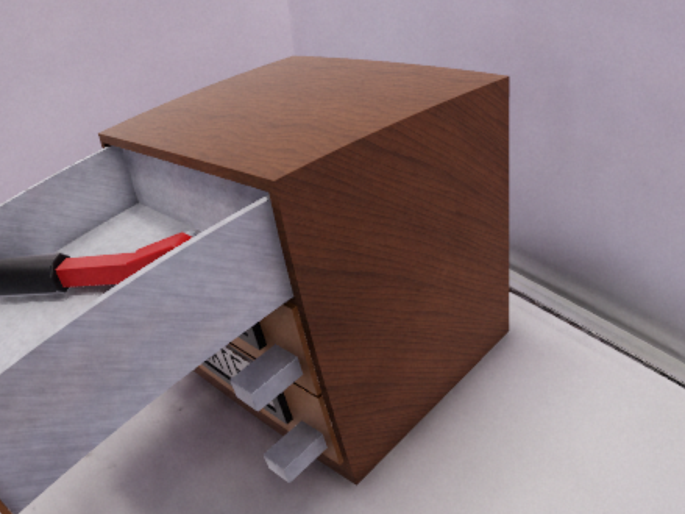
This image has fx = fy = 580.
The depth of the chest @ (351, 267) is 29.3 centimetres.
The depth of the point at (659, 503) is 28.4 centimetres.
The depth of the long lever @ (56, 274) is 31.4 centimetres.
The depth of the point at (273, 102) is 35.6 centimetres.
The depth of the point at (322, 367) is 29.7 centimetres.
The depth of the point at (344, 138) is 27.5 centimetres.
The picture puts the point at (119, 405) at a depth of 22.3 centimetres.
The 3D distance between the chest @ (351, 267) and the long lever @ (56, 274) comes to 17.4 centimetres.
